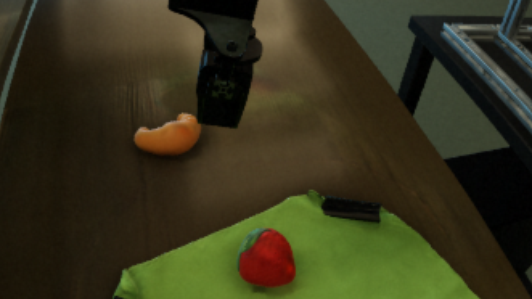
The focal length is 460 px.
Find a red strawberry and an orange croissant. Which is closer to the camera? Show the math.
Red strawberry: pixel (259, 251), depth ~ 30.6 cm
Orange croissant: pixel (185, 132), depth ~ 41.3 cm
Depths: 30.6 < 41.3
Answer: red strawberry
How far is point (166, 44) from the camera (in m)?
0.564
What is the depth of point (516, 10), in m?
0.557
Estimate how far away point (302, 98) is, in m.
0.501
